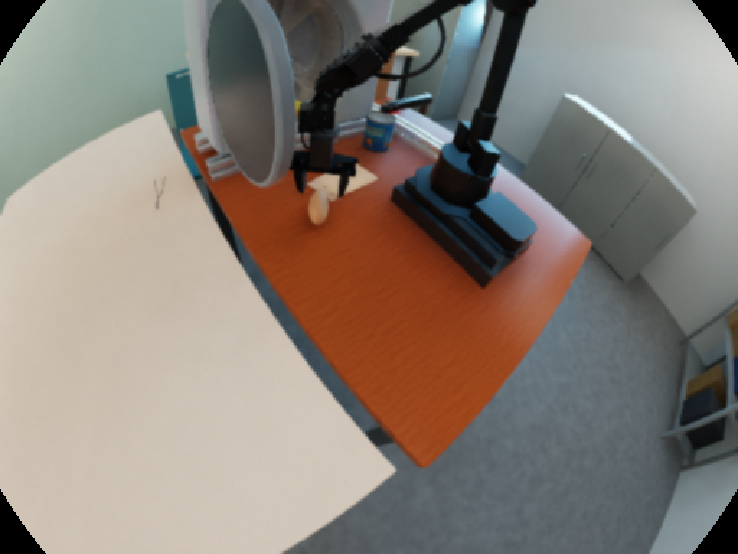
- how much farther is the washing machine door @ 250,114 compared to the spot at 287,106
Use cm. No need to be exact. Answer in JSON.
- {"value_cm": 5}
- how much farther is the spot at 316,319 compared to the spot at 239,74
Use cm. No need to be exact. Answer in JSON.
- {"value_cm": 12}
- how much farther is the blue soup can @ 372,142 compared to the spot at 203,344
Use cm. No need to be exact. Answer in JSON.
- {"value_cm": 27}
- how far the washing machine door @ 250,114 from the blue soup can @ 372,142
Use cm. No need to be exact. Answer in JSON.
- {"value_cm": 37}
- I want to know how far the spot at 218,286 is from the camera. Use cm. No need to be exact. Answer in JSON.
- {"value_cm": 39}
